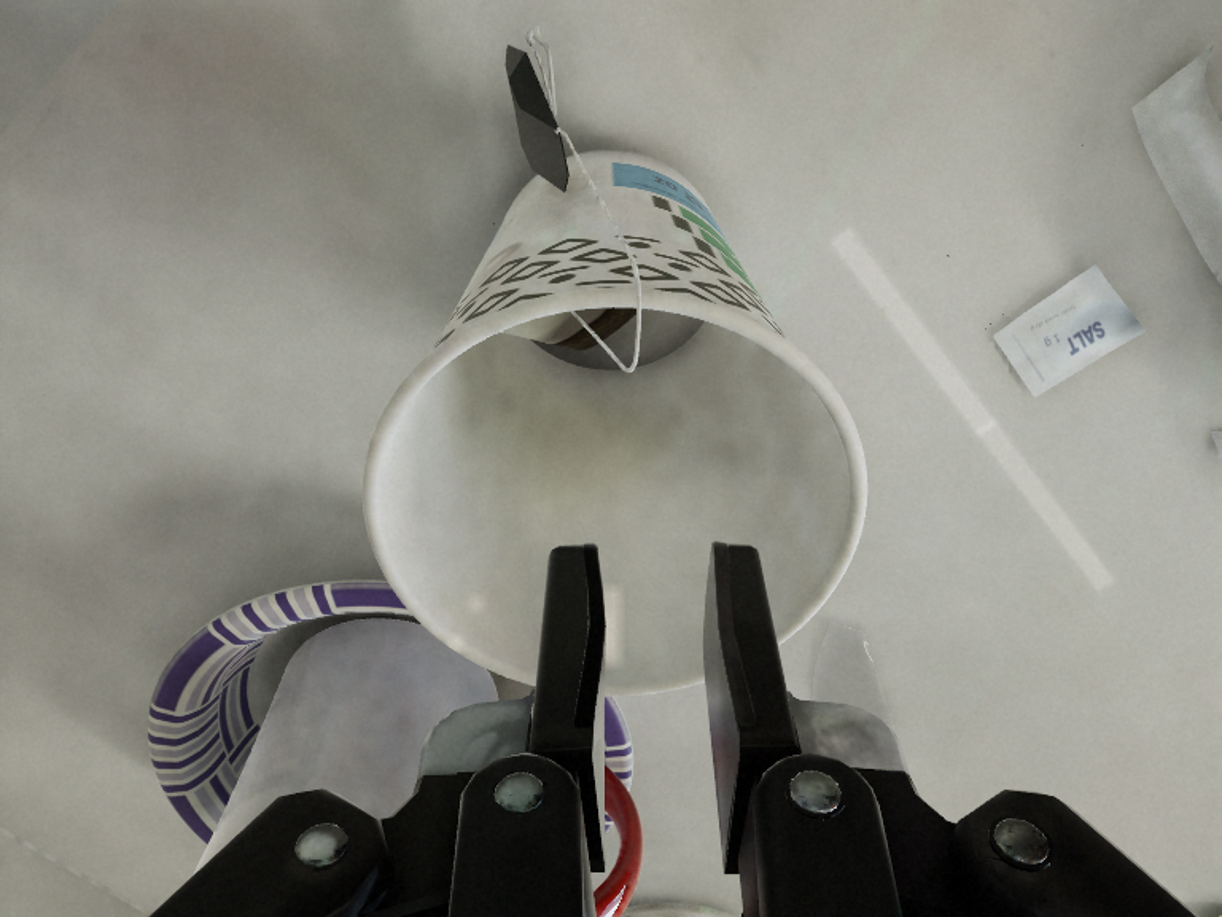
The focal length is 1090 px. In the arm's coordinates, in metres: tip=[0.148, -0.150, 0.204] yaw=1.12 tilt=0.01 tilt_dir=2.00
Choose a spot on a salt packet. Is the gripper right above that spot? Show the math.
Salt packet: at (1068, 343)
Spot straight below the gripper: (632, 250)
Gap right in the image: about 0.121 m
Gap up in the image: about -0.038 m
Image right, in the arm's axes = (cos(yaw), sin(yaw)) = (cos(1.12), sin(1.12)) = (0.436, 0.900)
Image up, in the arm's axes = (-sin(yaw), cos(yaw)) = (-0.900, 0.436)
Move = gap right * image right + gap up * image up = 0.121 * (0.436, 0.900) + (-0.038) * (-0.900, 0.436) = (0.087, 0.092) m
New position = tip + move = (0.148, -0.150) + (0.087, 0.092) = (0.235, -0.058) m
Distance to move = sqrt(0.087^2 + 0.092^2) = 0.127 m
Lined up (within 0.02 m)? 0.127 >= 0.02, so no
